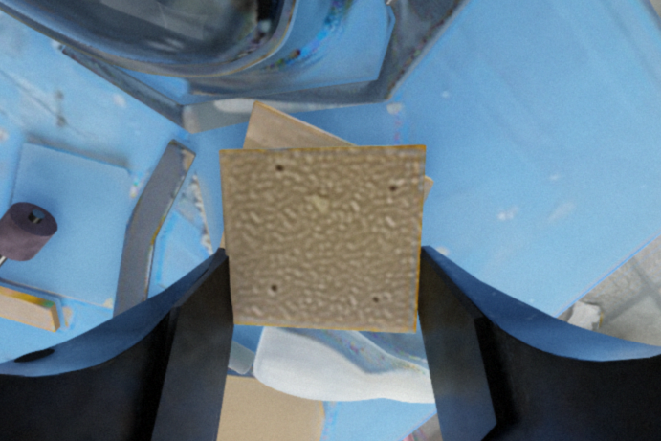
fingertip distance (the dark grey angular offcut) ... 3.0 in
